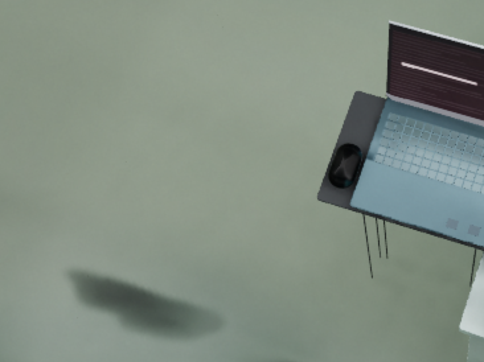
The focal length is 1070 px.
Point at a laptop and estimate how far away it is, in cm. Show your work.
Location: (454, 173)
Endpoints: (427, 229), (477, 45)
Size in the image = sqrt((477 - 427)^2 + (229 - 45)^2) = 191 px
Physical size ≈ 38.5 cm
Depth = focal length * physical size / size in the image = 1070 * 38.5 / 191 = 215.7 cm
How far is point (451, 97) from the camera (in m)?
2.137
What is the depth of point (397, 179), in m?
2.162
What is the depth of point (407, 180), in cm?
216.0
